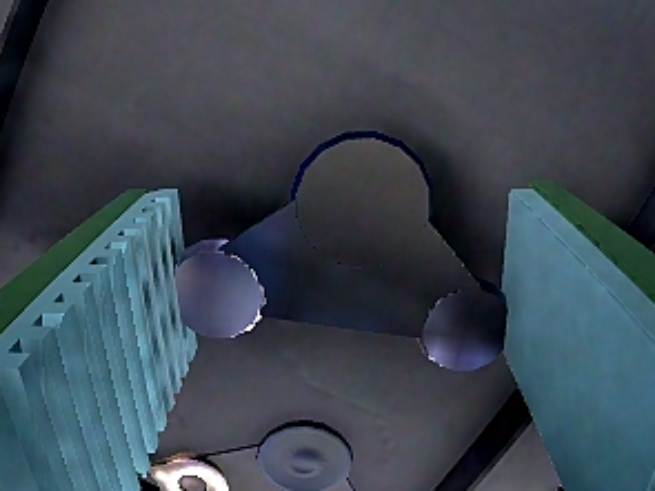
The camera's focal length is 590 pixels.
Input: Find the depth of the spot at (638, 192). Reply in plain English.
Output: The distance between the lens and the spot at (638, 192) is 8.8 cm.
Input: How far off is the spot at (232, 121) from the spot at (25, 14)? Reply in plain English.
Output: A straight line from the spot at (25, 14) to the spot at (232, 121) would be 3.5 cm long.
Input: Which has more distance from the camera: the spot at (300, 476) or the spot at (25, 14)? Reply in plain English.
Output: When the spot at (25, 14) and the spot at (300, 476) are compared by camera distance, the farther is the spot at (300, 476).
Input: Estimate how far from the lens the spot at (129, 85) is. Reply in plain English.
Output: The distance between the lens and the spot at (129, 85) is 8.3 cm.
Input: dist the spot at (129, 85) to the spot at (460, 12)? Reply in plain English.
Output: Measured in 3D, the distance from the spot at (129, 85) to the spot at (460, 12) is 4.9 cm.
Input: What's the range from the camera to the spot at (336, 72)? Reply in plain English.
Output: From the viewpoint of this photo, the spot at (336, 72) is 8.2 cm away.
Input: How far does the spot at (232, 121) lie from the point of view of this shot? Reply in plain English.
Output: The photo places the spot at (232, 121) at a depth of 8.5 cm.
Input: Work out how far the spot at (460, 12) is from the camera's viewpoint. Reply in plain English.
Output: Looking through the camera, the spot at (460, 12) is about 7.9 cm away.
